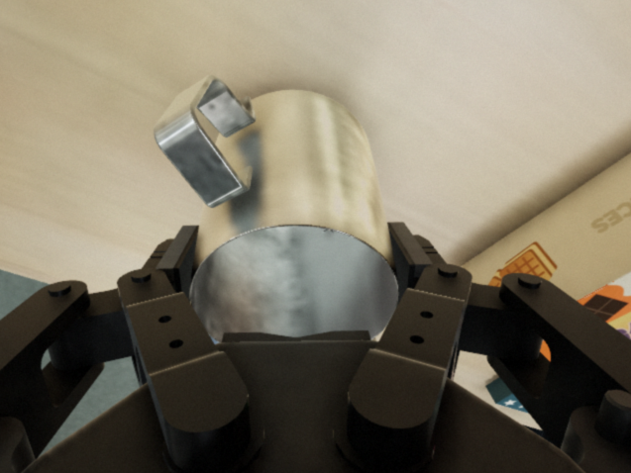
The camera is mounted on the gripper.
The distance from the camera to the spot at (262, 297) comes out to 166 mm.
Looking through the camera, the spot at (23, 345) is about 81 mm away.
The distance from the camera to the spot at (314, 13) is 161 mm.
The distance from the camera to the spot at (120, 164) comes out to 199 mm.
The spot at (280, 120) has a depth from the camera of 145 mm.
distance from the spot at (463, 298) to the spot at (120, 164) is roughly 169 mm
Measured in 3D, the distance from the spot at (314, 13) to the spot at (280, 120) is 49 mm.
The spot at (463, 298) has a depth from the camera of 101 mm.
